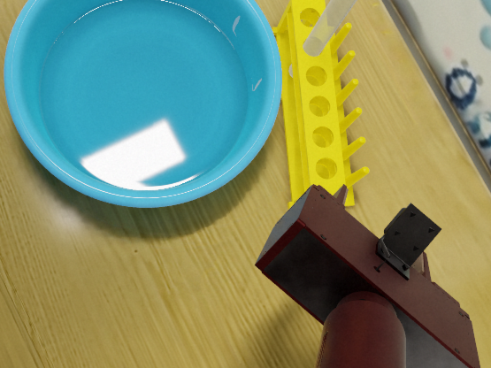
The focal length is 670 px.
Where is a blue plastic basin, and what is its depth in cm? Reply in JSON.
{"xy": [186, 80], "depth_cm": 72.9}
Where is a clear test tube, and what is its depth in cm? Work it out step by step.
Pixel: (341, 8)
Edge pixels: (323, 10), (341, 23)
Size in the image = √((341 − 323)² + (23 − 10)²) = 22 px
True size ≈ 1.9 cm
Depth = focal length × true size / size in the image = 670 × 1.9 / 22 = 57.9 cm
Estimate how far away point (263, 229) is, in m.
0.72
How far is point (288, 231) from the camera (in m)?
0.40
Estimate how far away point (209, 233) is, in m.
0.71
